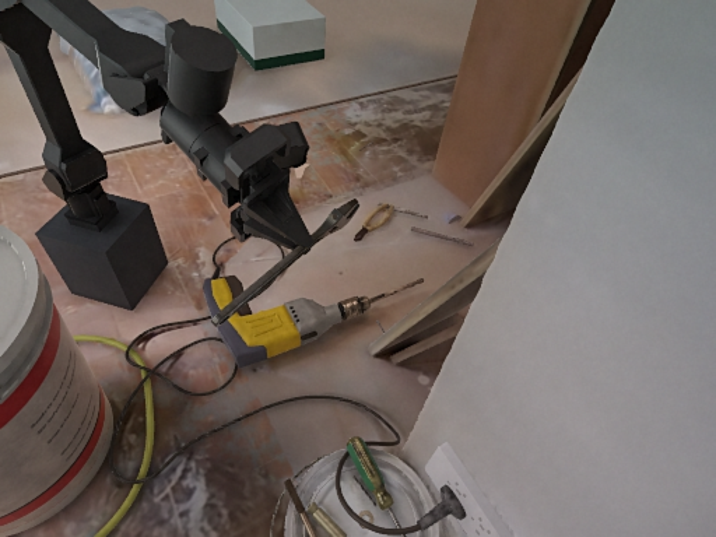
### What's the depth of the green handled screwdriver seen at <362, 453> in this frame? [centimeters] Round it.
57 cm

### The thin wooden board seen at <399, 355> to the green handled screwdriver seen at <362, 453>, how far? [centimeters] Round it.
33 cm

### What's the depth to the yellow hose seen at <147, 463>? [centimeters] Round it.
75 cm

### Not the pixel distance, the real one: how far is the white wall socket seen at <444, 463> from the spot at pixel <434, 305>? [centimeters] Round it.
23 cm

### Which is closest to the camera between the thin wooden board seen at <399, 355> and the white wall socket seen at <444, 463>?
the white wall socket

